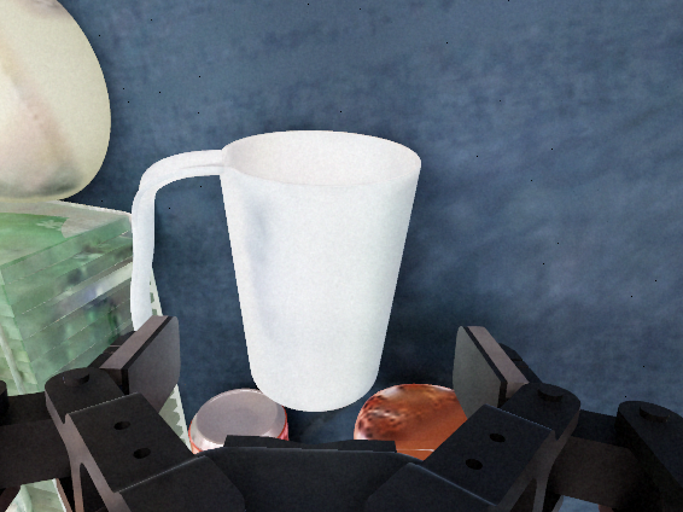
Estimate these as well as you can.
Query: Checking: how far is pixel x=196, y=124 from the white cup at x=340, y=231?
Result: Around 121 mm
Query: need distance pixel x=559, y=339 to pixel x=332, y=190
Result: Around 151 mm
Query: Is the white cup at x=340, y=231 nearer to the camera than pixel x=494, y=129, or the other way round?
Result: The white cup at x=340, y=231
Query: How far back from the lens is pixel x=559, y=339?
Result: Around 239 mm
Query: What's the distance from my viewpoint to pixel x=465, y=236?
Result: Around 231 mm
Query: If you measured from the camera, would pixel x=533, y=489 or pixel x=196, y=124 be closer?
Result: Pixel x=533, y=489
Query: Measure pixel x=533, y=489 to pixel x=494, y=129, straight line.
Result: Around 163 mm
